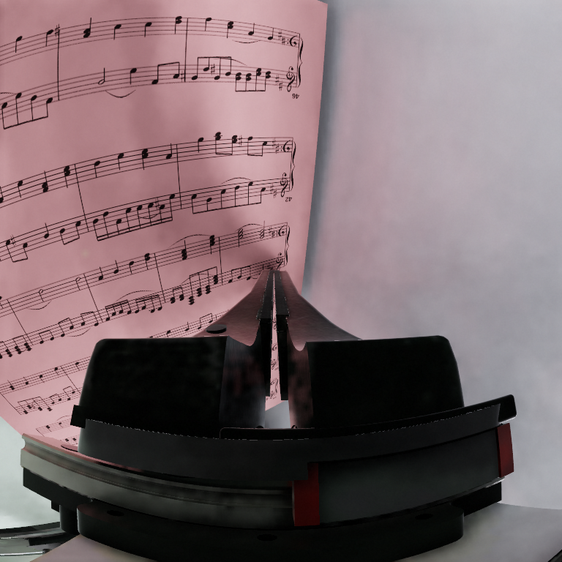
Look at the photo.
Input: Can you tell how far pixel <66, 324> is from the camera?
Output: 99 mm
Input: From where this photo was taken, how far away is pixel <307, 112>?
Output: 115 mm
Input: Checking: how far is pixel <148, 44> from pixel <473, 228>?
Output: 131 mm
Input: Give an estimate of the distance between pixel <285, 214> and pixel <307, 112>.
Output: 53 mm
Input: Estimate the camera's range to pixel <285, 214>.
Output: 140 mm
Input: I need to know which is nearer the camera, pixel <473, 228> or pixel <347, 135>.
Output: Pixel <473, 228>
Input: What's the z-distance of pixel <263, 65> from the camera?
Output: 91 mm
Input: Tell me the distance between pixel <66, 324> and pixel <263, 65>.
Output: 141 mm
